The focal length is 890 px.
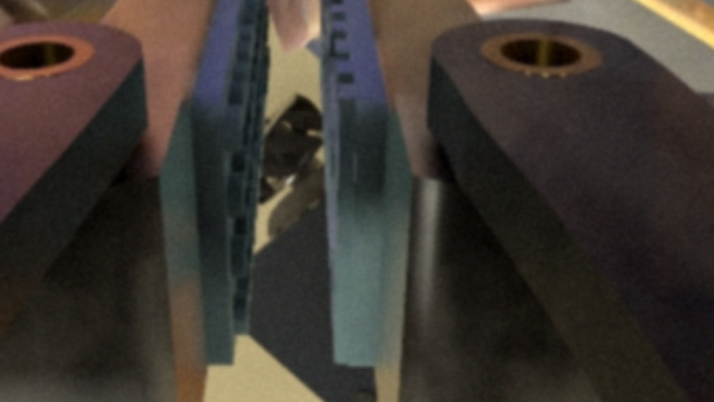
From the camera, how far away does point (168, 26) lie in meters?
0.065

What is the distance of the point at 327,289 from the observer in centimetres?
95.3

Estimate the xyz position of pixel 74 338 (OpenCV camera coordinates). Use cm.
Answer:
(-1.5, 0.7, 4.7)

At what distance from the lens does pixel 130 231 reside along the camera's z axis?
4.4 centimetres

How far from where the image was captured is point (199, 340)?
62 millimetres

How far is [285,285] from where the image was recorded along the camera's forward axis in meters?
0.967

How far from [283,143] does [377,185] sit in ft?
3.208

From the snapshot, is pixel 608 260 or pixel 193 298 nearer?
pixel 608 260

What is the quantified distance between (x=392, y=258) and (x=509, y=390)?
0.033ft

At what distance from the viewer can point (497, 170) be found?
3.7cm

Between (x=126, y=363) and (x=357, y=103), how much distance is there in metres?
0.021

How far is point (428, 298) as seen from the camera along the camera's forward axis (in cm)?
4.7

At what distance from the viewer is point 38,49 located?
4.6 centimetres

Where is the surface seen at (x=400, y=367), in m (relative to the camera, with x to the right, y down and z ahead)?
(0.002, 0.009, 0.050)

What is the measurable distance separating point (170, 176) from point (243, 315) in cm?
2.1

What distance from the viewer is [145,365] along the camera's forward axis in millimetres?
48

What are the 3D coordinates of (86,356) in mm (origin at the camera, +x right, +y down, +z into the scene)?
(-15, 8, 48)
